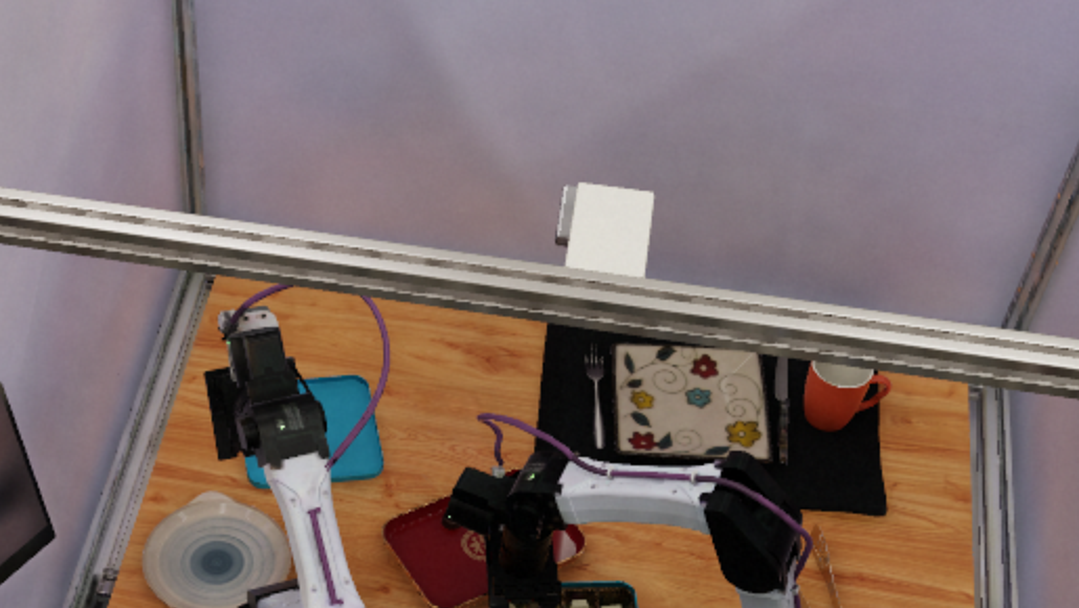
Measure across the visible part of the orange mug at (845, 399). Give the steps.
Physical span ≈ 10.2 cm
Opposite edges: (804, 393), (875, 404)
Span in pixels = √((875 - 804)² + (404 - 393)²) = 72 px
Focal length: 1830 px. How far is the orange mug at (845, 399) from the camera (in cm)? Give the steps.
Distance = focal length × physical span / span in pixels = 1830 × 10.2 / 72 = 259.2 cm
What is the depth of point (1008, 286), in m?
2.590
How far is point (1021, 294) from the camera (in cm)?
255.6
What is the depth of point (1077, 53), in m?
2.283
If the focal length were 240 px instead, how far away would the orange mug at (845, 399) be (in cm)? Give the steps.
Distance = focal length × physical span / span in pixels = 240 × 10.2 / 72 = 34.0 cm
